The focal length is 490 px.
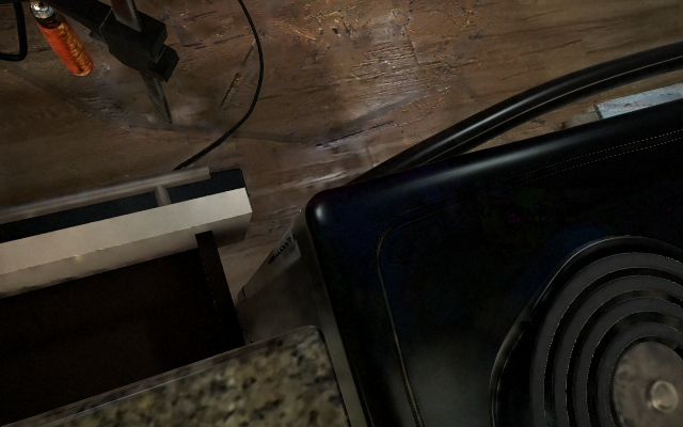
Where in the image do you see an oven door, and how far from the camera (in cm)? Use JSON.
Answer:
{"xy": [580, 82], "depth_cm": 38.1}

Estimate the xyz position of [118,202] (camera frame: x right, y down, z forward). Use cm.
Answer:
(-44.9, -2.3, 98.0)

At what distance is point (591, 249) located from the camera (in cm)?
27.1

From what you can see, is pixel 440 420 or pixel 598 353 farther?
pixel 598 353

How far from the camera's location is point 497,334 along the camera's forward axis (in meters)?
0.243

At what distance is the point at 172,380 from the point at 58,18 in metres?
0.259

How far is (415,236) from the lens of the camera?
0.802 feet

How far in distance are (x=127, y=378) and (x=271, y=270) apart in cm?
13.7

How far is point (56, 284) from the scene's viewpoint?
1.185ft

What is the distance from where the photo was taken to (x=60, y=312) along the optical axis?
358 mm

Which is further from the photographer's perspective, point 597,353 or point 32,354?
point 32,354

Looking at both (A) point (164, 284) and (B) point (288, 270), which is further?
(A) point (164, 284)

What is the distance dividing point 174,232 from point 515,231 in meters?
0.204

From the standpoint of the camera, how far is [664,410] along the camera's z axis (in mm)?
246

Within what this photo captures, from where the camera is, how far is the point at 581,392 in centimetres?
23.4

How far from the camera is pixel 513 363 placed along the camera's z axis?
26.3 cm

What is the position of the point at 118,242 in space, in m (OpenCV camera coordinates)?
(-0.136, 0.018, 0.296)

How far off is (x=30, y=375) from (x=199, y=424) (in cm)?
17.6
